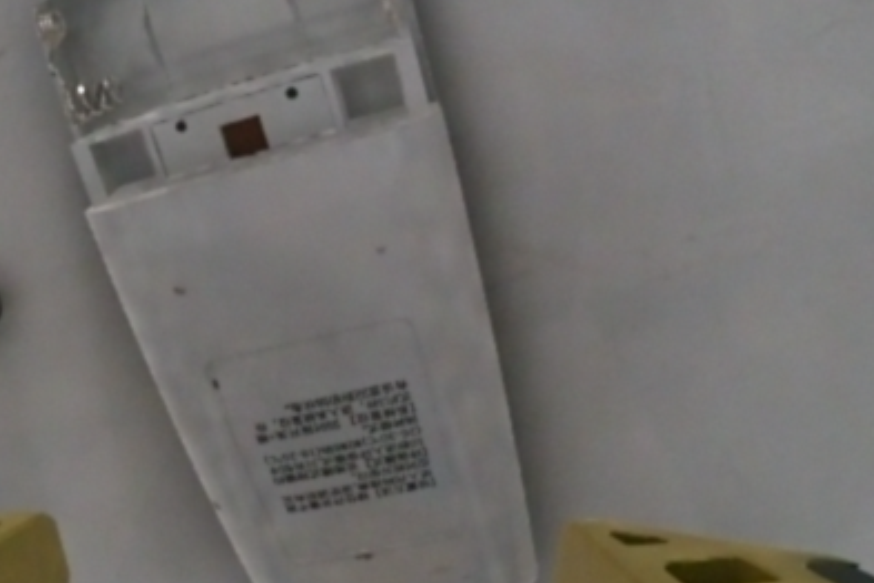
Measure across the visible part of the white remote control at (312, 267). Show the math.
True size ≈ 5.2 cm
Endpoints: (127, 317), (468, 226)
Size in the image = √((468 - 127)² + (317 - 226)²) = 353 px
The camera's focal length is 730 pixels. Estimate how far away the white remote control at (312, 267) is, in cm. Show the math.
Distance from the camera = focal length × true size / size in the image = 730 × 5.2 / 353 = 10.8 cm
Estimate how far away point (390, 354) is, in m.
0.107
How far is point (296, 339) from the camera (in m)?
0.106
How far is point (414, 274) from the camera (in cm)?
10.1
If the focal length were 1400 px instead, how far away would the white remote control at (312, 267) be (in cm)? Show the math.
Distance from the camera = focal length × true size / size in the image = 1400 × 5.2 / 353 = 20.6 cm
